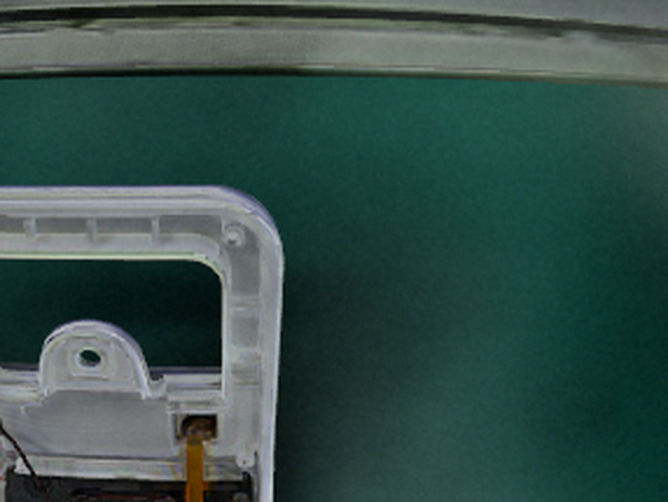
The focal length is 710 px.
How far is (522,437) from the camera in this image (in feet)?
0.620

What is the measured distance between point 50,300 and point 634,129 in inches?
7.63

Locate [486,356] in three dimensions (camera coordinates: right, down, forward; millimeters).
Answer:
(43, 30, 195)

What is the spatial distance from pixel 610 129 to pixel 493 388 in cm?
9.7

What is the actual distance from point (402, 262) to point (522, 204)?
0.043 metres

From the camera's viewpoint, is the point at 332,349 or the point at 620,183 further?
the point at 620,183

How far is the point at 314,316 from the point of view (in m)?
0.191

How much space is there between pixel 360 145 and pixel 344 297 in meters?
0.047

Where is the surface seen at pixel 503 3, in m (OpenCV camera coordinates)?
(0.060, -0.083, 0.228)

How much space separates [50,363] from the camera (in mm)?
132

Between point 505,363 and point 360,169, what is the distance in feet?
0.230

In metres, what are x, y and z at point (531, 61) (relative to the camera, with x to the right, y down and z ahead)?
(0.066, -0.060, 0.222)

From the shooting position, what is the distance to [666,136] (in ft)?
0.748

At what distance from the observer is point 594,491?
0.614ft

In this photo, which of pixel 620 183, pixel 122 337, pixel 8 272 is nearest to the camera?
pixel 122 337

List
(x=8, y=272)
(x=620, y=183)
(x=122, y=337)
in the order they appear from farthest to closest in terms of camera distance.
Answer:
(x=620, y=183)
(x=8, y=272)
(x=122, y=337)

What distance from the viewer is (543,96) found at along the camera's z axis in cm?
22.5

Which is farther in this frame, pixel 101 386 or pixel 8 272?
pixel 8 272

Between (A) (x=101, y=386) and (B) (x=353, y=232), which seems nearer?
(A) (x=101, y=386)

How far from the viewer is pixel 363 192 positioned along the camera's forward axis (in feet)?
0.671

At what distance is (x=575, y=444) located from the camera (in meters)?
0.191

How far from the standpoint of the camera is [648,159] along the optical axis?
0.224 m

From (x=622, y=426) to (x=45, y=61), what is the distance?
205 mm
